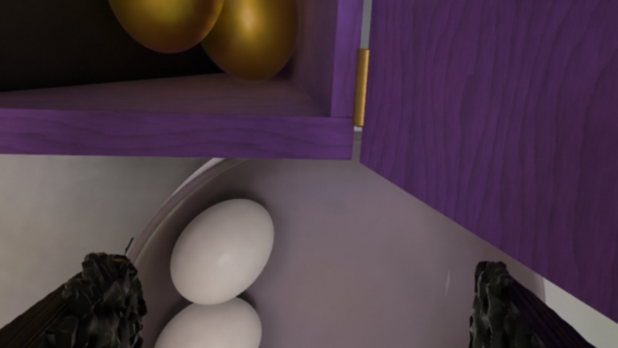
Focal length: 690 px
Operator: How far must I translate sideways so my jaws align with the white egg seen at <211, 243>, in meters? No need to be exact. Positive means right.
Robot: -0.05
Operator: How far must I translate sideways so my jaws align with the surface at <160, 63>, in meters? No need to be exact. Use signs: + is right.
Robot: -0.07
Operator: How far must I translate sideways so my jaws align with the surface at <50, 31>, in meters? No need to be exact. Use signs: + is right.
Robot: -0.09
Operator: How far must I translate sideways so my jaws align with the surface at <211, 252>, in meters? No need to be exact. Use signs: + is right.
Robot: -0.05
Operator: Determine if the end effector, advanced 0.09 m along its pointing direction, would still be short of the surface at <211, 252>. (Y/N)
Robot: Y.
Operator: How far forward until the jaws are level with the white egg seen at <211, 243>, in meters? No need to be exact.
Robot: 0.18
